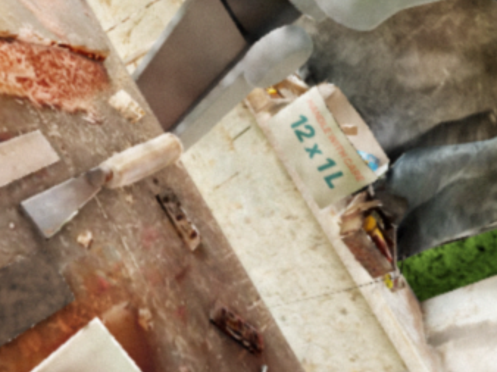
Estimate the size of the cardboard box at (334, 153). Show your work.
True size ≈ 36.3 cm
Edges: (299, 97), (357, 189)
Size in the image = sqrt((357 - 299)^2 + (189 - 97)^2) = 109 px
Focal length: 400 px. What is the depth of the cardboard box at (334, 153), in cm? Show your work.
Depth = focal length * true size / size in the image = 400 * 36.3 / 109 = 133.2 cm
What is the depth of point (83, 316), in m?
0.348
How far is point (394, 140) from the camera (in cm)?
152.2
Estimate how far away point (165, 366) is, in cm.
38.3
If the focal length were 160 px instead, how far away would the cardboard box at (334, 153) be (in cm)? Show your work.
Depth = focal length * true size / size in the image = 160 * 36.3 / 109 = 53.3 cm
